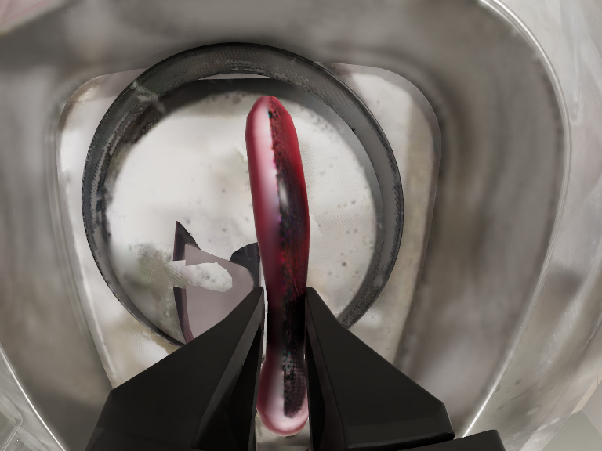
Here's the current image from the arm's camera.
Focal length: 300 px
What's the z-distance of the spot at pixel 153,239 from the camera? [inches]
10.0 inches
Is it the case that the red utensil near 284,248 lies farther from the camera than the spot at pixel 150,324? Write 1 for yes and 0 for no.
0
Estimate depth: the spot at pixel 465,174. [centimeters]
21.6 centimeters
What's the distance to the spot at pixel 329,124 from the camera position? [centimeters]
23.5 centimeters
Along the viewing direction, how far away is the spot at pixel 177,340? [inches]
10.8 inches
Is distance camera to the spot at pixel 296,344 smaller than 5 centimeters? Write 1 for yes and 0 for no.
0
